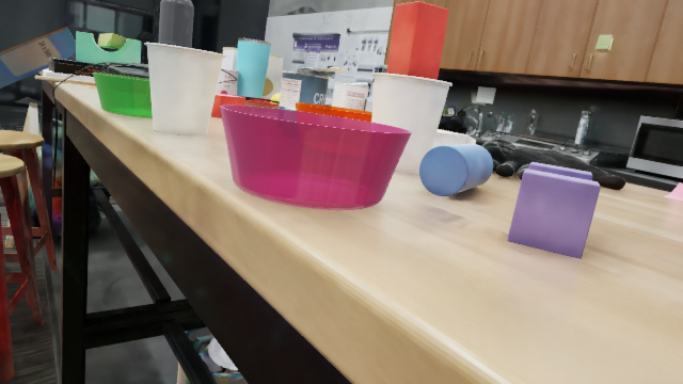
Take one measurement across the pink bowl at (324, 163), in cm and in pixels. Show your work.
Actual size: about 9.7 cm
Edge pixels: (227, 148), (393, 172)
Size in the image = sqrt((393 - 227)^2 + (172 - 148)^2) = 168 px
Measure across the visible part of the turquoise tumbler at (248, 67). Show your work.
Actual size: about 8.0 cm
Edge pixels: (237, 66), (266, 70)
Size in the image = sqrt((266 - 237)^2 + (70 - 66)^2) = 29 px
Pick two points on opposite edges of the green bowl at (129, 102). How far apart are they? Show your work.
Actual size: about 5.1 cm
Edge pixels: (120, 115), (125, 75)
Size in the image = sqrt((125 - 120)^2 + (115 - 75)^2) = 40 px
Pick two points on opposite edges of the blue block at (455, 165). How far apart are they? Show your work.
Actual size: about 3.6 cm
Edge pixels: (454, 145), (457, 192)
Size in the image = sqrt((457 - 454)^2 + (192 - 145)^2) = 47 px
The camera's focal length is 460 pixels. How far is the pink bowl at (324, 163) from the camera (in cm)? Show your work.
Distance = focal length * actual size / size in the image = 460 * 9.7 / 168 = 26.6 cm
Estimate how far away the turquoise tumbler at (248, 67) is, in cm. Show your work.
Distance = focal length * actual size / size in the image = 460 * 8.0 / 29 = 126.9 cm
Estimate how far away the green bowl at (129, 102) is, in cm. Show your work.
Distance = focal length * actual size / size in the image = 460 * 5.1 / 40 = 58.6 cm
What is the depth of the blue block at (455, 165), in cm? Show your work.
Distance = focal length * actual size / size in the image = 460 * 3.6 / 47 = 35.2 cm
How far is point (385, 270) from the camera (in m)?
0.184
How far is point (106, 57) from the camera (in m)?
1.235
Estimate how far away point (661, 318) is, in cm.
17.4
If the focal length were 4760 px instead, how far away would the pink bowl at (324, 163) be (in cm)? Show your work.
Distance = focal length * actual size / size in the image = 4760 * 9.7 / 168 = 274.8 cm
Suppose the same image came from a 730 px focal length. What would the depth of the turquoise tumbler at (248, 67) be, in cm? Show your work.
Distance = focal length * actual size / size in the image = 730 * 8.0 / 29 = 201.4 cm
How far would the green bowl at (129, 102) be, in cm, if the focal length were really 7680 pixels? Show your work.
Distance = focal length * actual size / size in the image = 7680 * 5.1 / 40 = 979.2 cm
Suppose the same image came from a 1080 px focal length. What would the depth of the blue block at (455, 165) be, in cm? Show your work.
Distance = focal length * actual size / size in the image = 1080 * 3.6 / 47 = 82.7 cm
